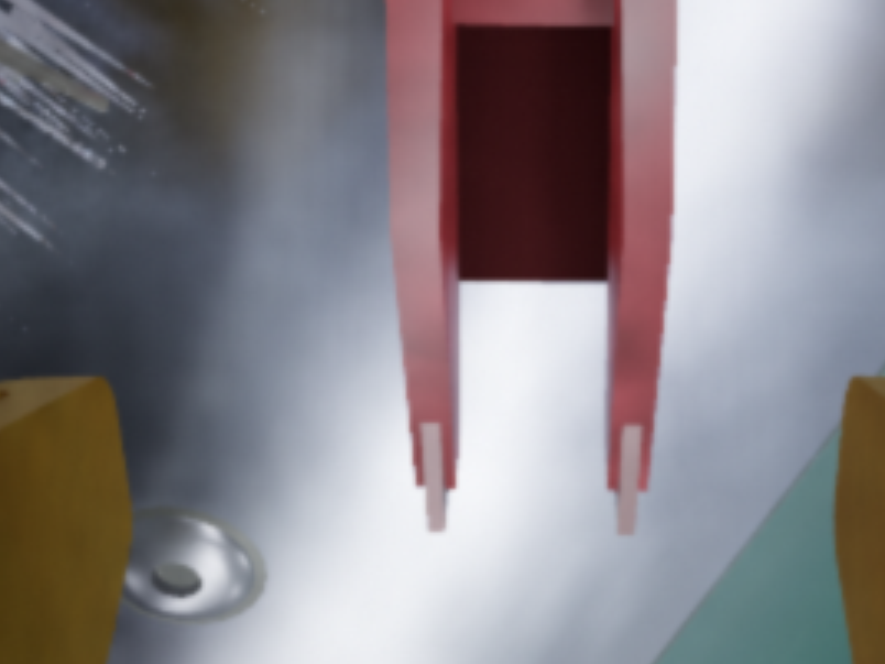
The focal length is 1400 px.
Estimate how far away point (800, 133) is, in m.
0.11
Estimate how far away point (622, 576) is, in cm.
14.2
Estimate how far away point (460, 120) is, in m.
0.11
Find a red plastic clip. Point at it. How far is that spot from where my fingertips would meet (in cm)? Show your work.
Where the fingertips would meet: at (481, 433), depth: about 10.2 cm
Red plastic clip: at (500, 189), depth: about 11.1 cm
Forward = object depth - fingertip depth = 11.1 - 10.2 = 0.9 cm
Right of the fingertips: about 0.1 cm
Down from the fingertips: about -1.8 cm
Distance = sqrt(forward^2 + right^2 + down^2) = sqrt(0.9^2 + 0.1^2 + (-1.8)^2) = 2.0 cm
